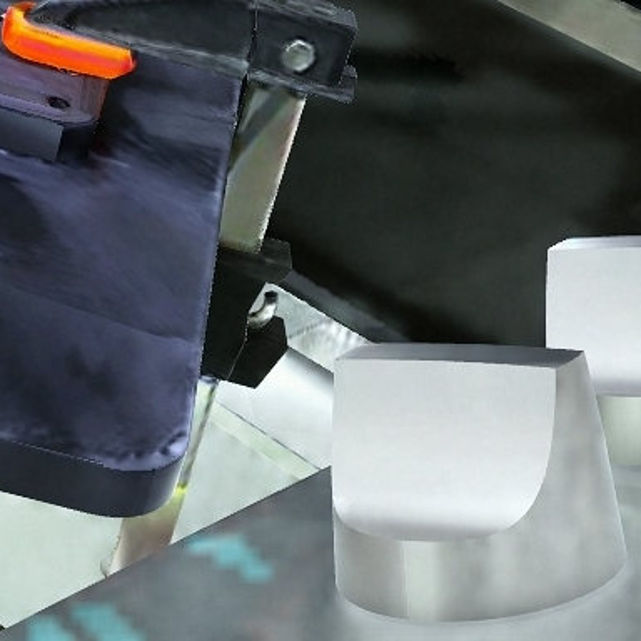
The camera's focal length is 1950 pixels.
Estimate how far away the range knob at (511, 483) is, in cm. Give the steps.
Actual span ≈ 4.7 cm
Endpoints: (332, 483), (614, 483)
Span in pixels = 614 - 332 = 282 px
Distance = focal length × actual span / span in pixels = 1950 × 4.7 / 282 = 32.5 cm
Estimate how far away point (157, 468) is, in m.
0.45
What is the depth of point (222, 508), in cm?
125.6
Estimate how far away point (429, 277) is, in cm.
124.6
